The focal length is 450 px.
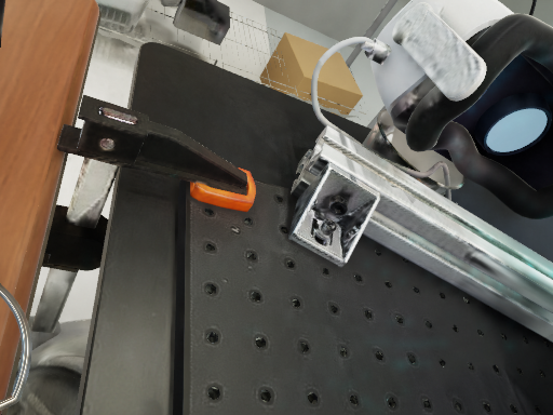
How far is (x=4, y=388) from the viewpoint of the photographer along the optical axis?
0.502 feet

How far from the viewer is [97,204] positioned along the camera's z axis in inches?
10.45

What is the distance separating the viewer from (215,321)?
21.3cm

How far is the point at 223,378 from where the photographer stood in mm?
197

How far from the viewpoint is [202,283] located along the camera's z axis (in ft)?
0.73

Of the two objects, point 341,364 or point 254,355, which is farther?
point 341,364

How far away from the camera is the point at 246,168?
318 millimetres

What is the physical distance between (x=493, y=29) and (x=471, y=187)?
0.27 m

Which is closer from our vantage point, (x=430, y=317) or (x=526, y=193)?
(x=430, y=317)

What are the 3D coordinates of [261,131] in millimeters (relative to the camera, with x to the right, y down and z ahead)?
(-12, -61, 357)

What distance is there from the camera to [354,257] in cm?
29.6

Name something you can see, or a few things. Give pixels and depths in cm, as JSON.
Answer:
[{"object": "silver pot", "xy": [27, 353], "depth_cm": 10.7}]

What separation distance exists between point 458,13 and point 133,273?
23.9 centimetres

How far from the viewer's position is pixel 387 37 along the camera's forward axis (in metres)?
0.31

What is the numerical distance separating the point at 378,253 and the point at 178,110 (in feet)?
0.58

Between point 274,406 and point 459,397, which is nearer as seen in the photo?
point 274,406

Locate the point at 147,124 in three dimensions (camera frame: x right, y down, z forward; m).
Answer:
(-0.066, -0.042, 0.227)

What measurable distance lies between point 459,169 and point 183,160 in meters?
0.23
